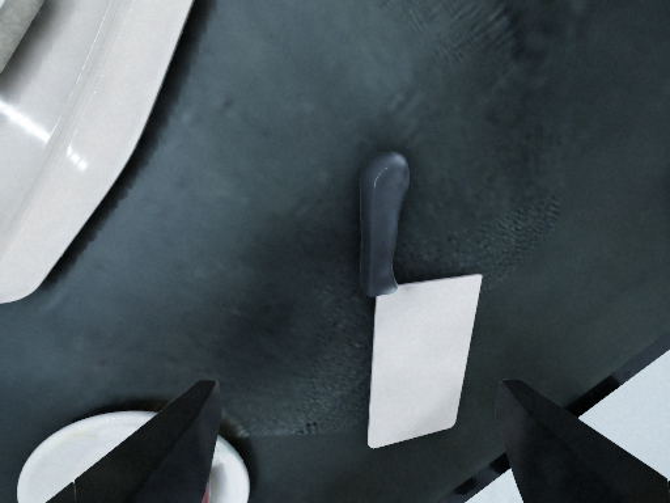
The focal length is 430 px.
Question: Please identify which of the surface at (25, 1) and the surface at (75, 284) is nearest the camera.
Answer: The surface at (25, 1).

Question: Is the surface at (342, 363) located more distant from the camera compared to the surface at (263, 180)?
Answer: Yes.

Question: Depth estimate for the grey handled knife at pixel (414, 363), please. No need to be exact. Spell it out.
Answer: Twenty centimetres.

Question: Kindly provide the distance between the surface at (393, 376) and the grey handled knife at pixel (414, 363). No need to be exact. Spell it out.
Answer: One centimetre.

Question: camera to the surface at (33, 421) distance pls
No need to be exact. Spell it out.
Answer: Nineteen centimetres.

